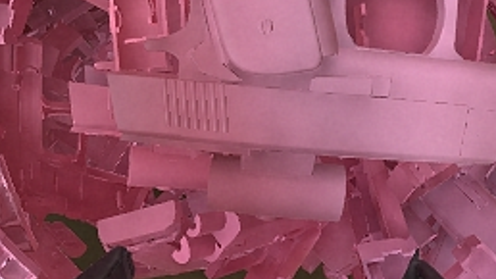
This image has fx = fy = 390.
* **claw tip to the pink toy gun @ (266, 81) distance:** 55 mm
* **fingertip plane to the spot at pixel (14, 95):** 95 mm
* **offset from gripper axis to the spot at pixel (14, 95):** Left by 150 mm, up by 3 mm
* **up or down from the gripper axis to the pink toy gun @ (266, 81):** Up
